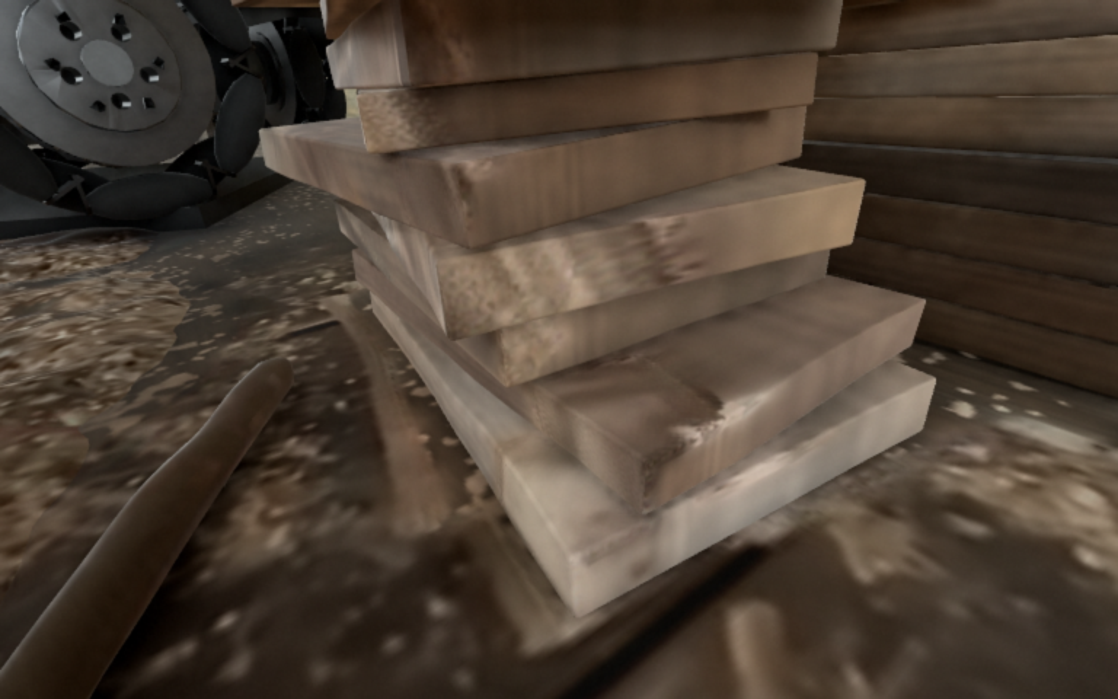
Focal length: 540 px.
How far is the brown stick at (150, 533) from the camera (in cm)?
8.9
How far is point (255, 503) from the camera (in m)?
0.111
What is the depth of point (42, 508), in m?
0.112
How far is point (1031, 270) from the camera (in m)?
0.137
